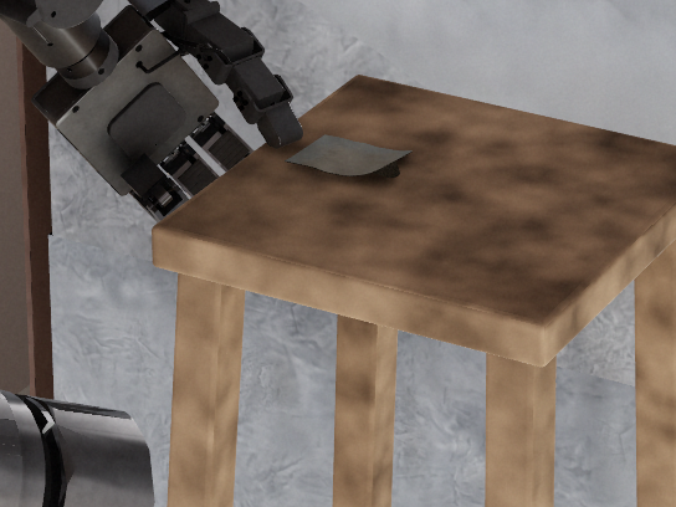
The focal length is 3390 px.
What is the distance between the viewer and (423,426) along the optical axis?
8.890 ft

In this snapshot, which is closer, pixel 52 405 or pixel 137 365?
pixel 52 405

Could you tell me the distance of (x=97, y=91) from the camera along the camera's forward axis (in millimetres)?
2273

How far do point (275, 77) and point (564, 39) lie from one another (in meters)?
0.312

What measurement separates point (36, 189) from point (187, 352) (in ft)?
2.289

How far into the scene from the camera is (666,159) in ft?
7.394

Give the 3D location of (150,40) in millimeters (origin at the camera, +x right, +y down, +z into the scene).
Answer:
(-126, -143, 2276)

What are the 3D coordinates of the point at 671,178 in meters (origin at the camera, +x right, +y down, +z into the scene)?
(0.219, -0.049, 2.228)

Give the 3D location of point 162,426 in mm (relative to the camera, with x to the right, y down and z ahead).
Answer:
(-148, 146, 2845)

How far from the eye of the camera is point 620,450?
103.34 inches

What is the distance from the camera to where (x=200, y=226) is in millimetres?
2160

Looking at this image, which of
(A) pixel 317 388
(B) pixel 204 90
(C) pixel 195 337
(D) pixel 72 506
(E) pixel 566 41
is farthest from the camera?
(A) pixel 317 388

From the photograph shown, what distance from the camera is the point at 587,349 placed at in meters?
2.602

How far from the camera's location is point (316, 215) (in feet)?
7.137

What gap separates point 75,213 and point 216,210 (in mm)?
632

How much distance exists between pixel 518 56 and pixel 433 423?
0.339 metres

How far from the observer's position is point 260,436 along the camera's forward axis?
2797 mm

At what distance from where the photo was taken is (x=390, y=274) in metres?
2.103

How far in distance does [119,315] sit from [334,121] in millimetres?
561

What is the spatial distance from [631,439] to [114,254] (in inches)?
18.52

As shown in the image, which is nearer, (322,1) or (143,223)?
(322,1)

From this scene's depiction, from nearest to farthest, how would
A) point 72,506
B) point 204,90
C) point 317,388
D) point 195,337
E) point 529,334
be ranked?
1. point 72,506
2. point 529,334
3. point 195,337
4. point 204,90
5. point 317,388

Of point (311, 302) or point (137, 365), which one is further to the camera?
point (137, 365)
